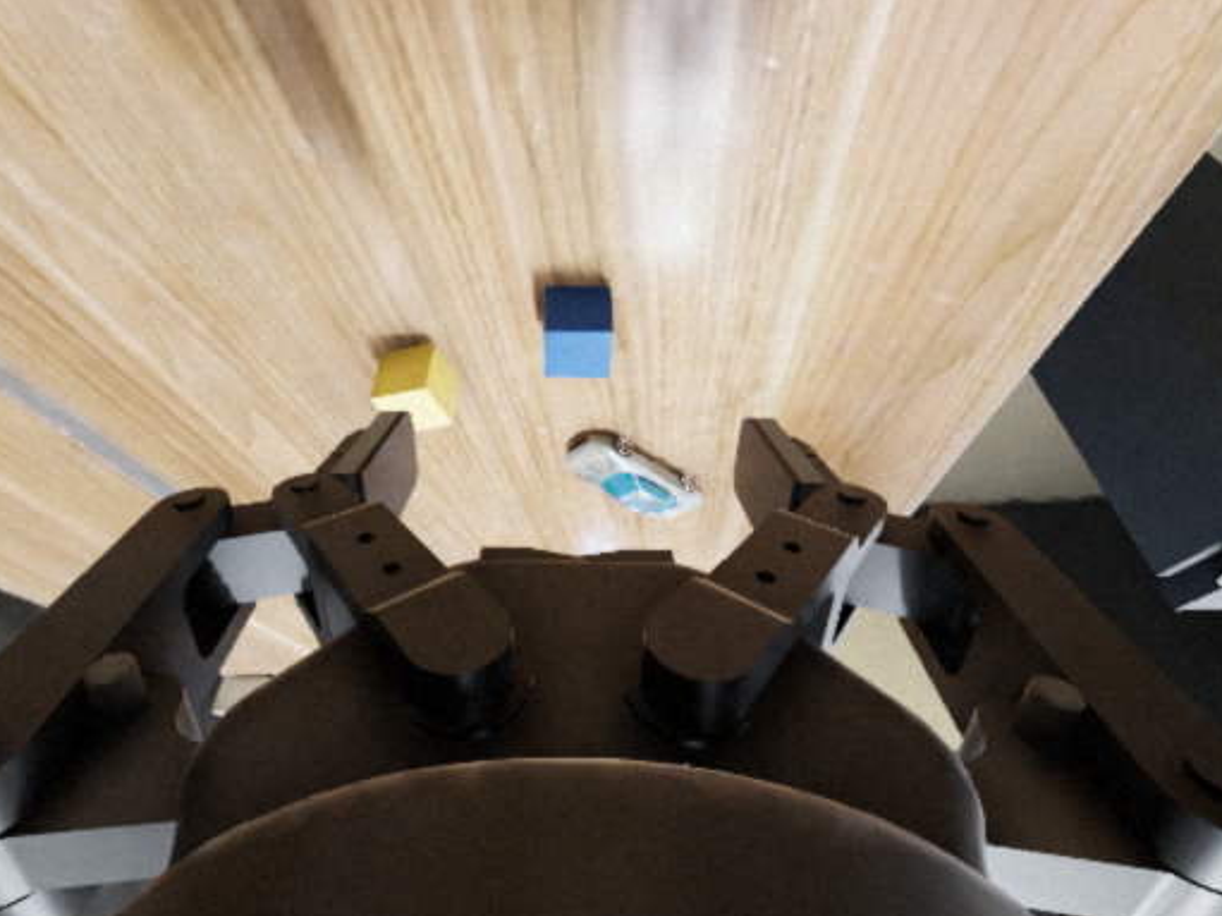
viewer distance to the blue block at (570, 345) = 0.209 metres.
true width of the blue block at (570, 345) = 0.025 metres.
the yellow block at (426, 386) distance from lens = 0.230 metres.
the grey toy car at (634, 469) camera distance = 0.301 metres.
